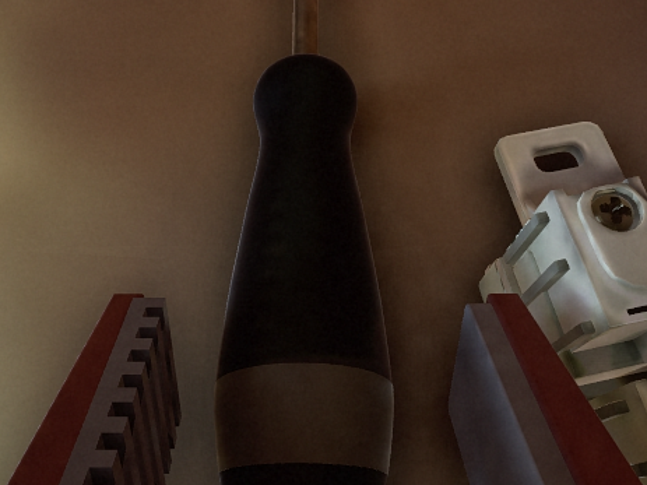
What is the true 3D distance from the spot at (644,133) to the spot at (454,354)? Measure in mm. Use a full sentence. -> Measured point to point, the spot at (644,133) and the spot at (454,354) are 59 millimetres apart.
How much farther off is the spot at (644,133) than the spot at (289,422)? Measure in mm. Use a full sentence. -> From the viewpoint, the spot at (644,133) is farther than the spot at (289,422) by approximately 49 millimetres.
depth of the spot at (263,119)
Measure in mm. Use a full sentence. -> The spot at (263,119) lies at roughly 103 millimetres from the camera.
Camera-to-spot at (84,372) range? Measure in mm. Use a full sentence. -> Seen from the camera, the spot at (84,372) lies at a depth of 63 millimetres.
Which one is closer to the lens, the spot at (355,382) or the spot at (296,51), in this image? Use a full sentence. -> Between the spot at (296,51) and the spot at (355,382), the nearer to the camera turns out to be the spot at (355,382).
How far away does the spot at (454,354) sit from the point where this was shot? Measure in mm. Use a full sentence. -> The spot at (454,354) sits 101 millimetres from the camera.
For the log: distance between the spot at (84,372) and the spot at (296,51)? Measure in mm. Use a full sentence. -> From the spot at (84,372) to the spot at (296,51) it is 72 millimetres.
